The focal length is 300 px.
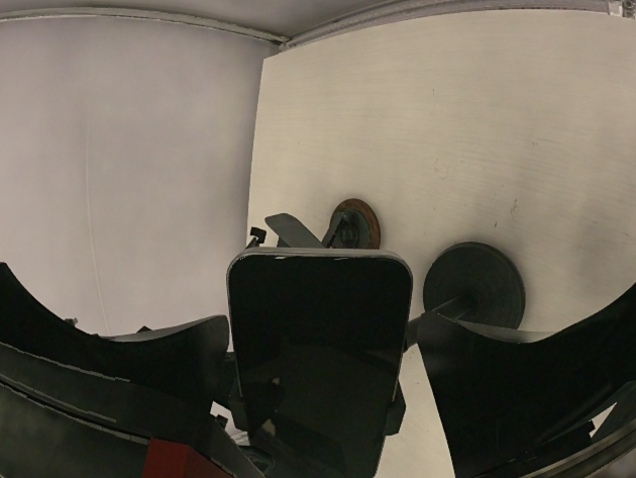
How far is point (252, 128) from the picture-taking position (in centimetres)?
65.3

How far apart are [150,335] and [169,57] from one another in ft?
2.039

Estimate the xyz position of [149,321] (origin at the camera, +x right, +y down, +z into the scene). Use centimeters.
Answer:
(-39.9, 19.6, 62.7)

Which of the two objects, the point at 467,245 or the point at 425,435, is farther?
the point at 425,435

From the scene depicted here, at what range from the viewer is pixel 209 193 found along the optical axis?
0.639 meters

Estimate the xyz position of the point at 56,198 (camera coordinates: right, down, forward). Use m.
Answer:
(-0.508, -0.079, 0.433)

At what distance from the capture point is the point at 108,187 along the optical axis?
0.498 m

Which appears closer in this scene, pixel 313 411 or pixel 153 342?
pixel 153 342

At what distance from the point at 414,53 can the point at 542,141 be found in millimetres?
181

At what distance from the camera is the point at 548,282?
0.212 m

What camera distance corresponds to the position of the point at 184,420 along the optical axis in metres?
0.016

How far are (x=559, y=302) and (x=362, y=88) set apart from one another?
34.0 centimetres

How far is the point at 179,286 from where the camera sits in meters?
0.654

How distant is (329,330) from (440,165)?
245mm

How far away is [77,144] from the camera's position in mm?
432

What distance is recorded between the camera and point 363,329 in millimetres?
115

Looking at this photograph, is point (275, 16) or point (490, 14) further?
point (275, 16)
